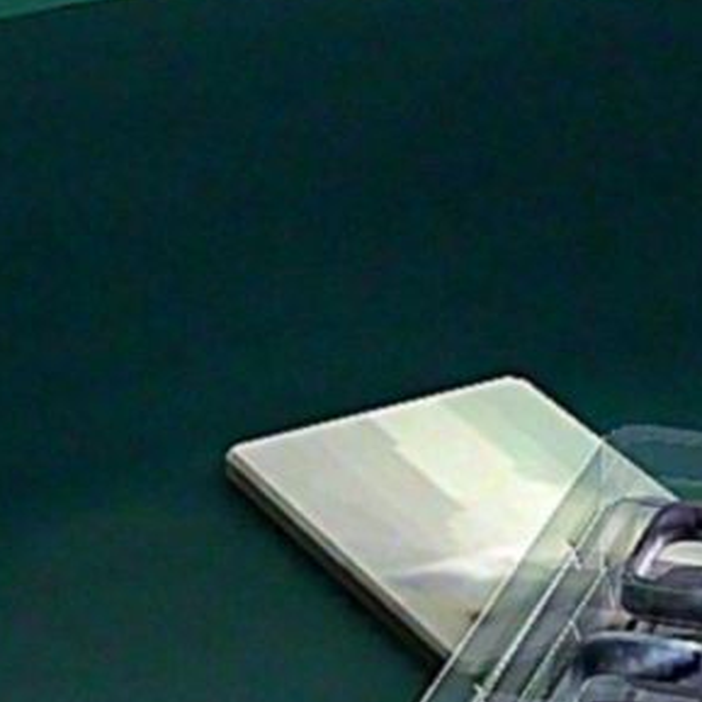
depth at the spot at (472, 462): 117 cm
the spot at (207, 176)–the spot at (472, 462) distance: 27 cm
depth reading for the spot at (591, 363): 125 cm
